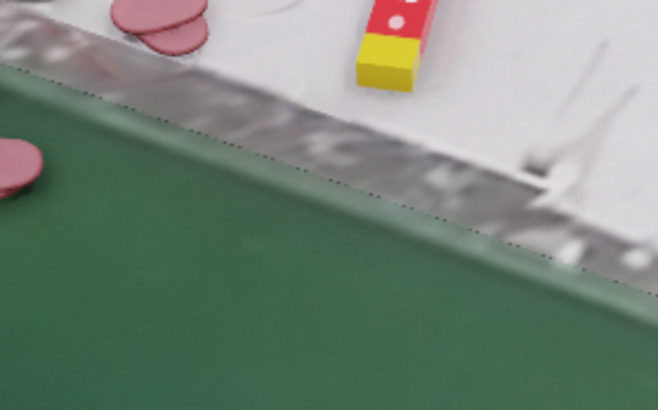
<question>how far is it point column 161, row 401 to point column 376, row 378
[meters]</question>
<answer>~0.068 meters</answer>
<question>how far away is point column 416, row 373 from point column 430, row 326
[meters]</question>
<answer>~0.020 meters</answer>
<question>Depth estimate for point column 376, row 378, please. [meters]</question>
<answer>~0.877 meters</answer>
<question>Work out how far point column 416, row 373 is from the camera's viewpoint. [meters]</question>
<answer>~0.877 meters</answer>
